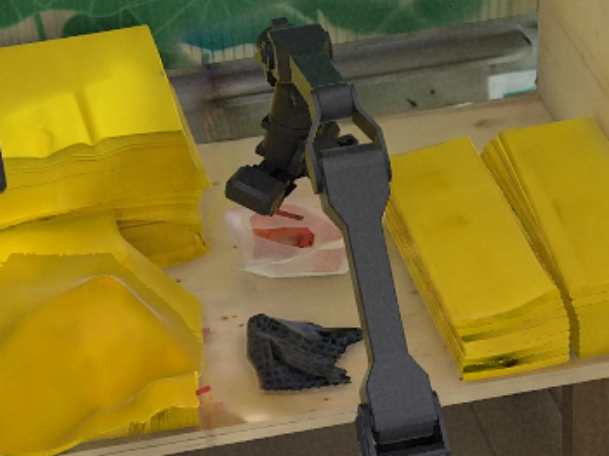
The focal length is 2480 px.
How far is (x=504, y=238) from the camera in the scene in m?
2.931

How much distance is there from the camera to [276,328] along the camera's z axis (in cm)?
293.0

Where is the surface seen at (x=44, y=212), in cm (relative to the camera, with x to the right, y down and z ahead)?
(-31.7, -1.9, 302.0)

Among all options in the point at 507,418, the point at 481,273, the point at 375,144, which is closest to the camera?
the point at 375,144

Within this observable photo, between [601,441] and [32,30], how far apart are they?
2.967 feet

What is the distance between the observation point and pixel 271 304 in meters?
3.014

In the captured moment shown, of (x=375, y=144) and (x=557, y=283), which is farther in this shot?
(x=557, y=283)

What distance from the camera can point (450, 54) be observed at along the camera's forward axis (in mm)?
3377

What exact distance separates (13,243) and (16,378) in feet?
0.812

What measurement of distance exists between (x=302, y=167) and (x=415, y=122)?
0.470 meters

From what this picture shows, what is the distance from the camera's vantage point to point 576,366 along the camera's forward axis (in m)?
2.869

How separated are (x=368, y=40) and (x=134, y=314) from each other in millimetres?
731

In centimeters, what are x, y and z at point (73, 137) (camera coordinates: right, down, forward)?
(-27.7, -10.8, 298.0)

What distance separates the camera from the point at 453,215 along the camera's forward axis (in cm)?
299.0

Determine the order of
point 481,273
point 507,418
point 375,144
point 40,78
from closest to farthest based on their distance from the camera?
point 375,144 < point 481,273 < point 40,78 < point 507,418

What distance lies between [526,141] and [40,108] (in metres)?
0.608

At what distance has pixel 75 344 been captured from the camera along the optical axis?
9.264ft

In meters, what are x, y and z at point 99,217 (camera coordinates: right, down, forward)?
(-0.250, -0.013, 3.034)

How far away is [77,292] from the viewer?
2849 mm

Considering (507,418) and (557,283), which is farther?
(507,418)

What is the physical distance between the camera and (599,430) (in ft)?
10.419

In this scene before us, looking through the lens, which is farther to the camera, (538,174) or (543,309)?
(538,174)

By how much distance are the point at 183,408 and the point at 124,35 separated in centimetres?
61.5
